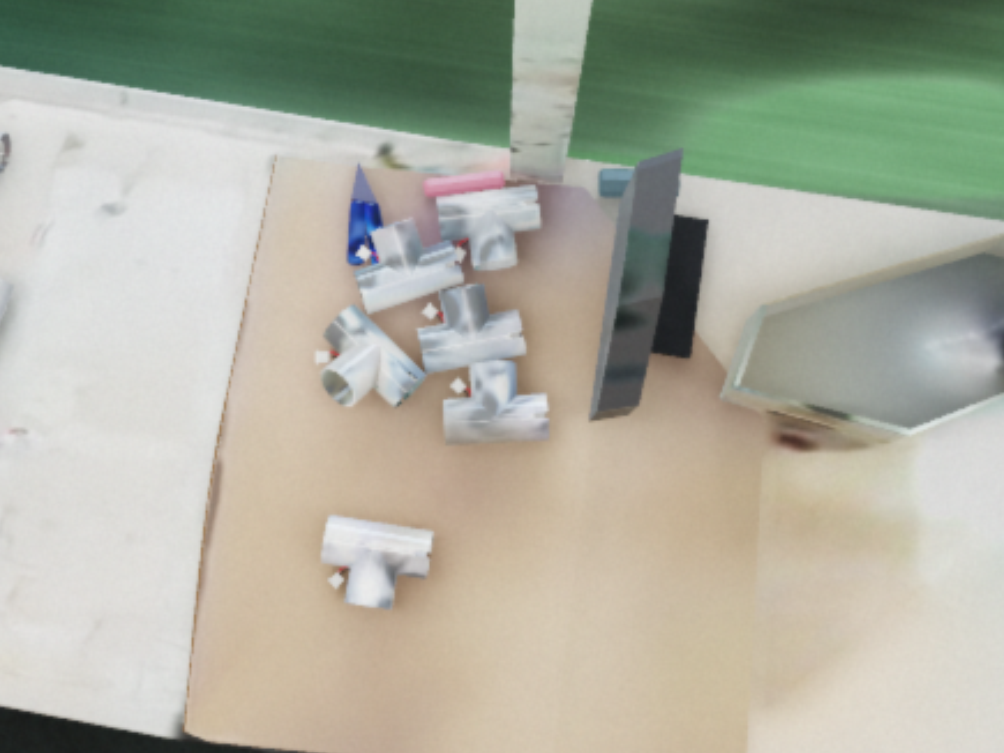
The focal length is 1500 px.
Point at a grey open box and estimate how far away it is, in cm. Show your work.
Position in the image: (887, 333)
Endpoints: (953, 247), (998, 399)
Size in the image = √((998 − 953)² + (399 − 247)²) = 159 px
Actual size ≈ 11.7 cm
Depth = focal length × actual size ÷ size in the image = 1500 × 11.7 ÷ 159 = 110.4 cm
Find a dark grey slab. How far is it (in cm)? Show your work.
Position in the image: (645, 262)
Endpoints: (637, 406), (673, 150)
Size in the image = √((673 − 637)² + (406 − 150)²) = 259 px
Actual size ≈ 16.8 cm
Depth = focal length × actual size ÷ size in the image = 1500 × 16.8 ÷ 259 = 97.3 cm
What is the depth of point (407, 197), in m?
1.115
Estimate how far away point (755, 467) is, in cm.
106.5
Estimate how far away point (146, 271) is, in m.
1.105
